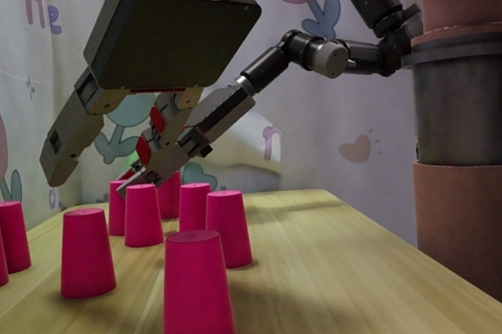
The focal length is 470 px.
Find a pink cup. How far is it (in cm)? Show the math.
Location: (197, 262)
Opposite edges: (163, 285), (228, 285)
Apparent span = 228 - 163 = 65 px
Actual span ≈ 4.9 cm
Depth = focal length × actual span / apparent span = 470 × 4.9 / 65 = 35.4 cm
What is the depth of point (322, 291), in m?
0.47
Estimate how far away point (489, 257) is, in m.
0.57
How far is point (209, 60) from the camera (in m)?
0.48
